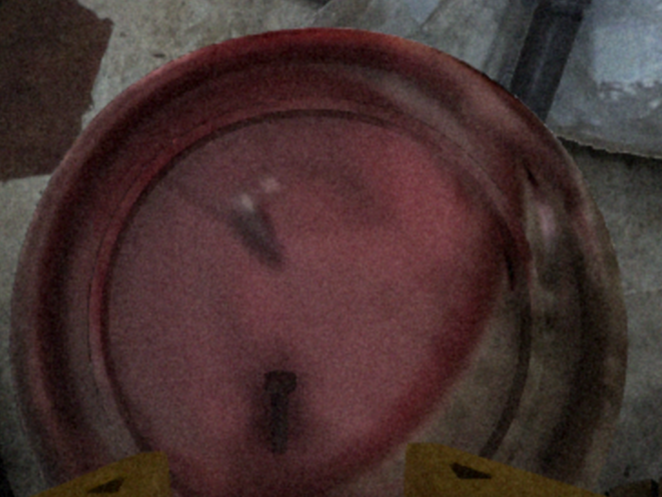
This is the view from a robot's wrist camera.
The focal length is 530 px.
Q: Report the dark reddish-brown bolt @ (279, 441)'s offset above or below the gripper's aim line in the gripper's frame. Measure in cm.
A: 2.8 centimetres down
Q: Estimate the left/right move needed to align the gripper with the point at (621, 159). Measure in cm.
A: 16.5 centimetres to the right
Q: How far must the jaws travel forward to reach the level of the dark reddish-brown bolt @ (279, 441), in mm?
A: roughly 35 millimetres
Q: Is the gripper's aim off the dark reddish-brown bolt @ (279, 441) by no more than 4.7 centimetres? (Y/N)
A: Y
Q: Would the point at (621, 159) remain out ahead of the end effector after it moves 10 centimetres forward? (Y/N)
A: Y
